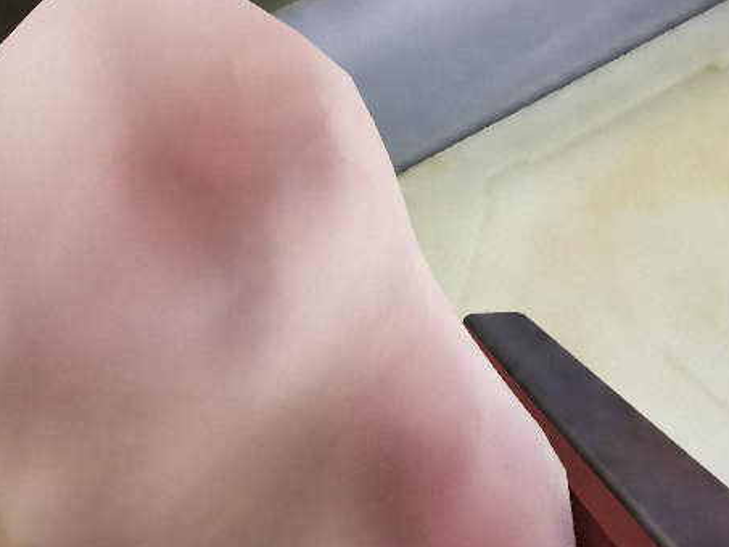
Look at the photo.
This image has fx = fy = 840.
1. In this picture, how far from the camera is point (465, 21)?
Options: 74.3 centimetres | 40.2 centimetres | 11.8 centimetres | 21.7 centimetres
40.2 centimetres
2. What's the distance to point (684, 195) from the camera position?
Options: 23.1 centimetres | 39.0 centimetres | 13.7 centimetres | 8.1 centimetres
39.0 centimetres
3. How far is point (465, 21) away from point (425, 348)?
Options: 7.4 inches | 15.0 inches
15.0 inches
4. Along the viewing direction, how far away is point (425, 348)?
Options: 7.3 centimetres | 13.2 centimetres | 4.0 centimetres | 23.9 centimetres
4.0 centimetres
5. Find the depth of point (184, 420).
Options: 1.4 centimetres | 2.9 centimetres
2.9 centimetres
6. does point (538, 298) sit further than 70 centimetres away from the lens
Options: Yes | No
No
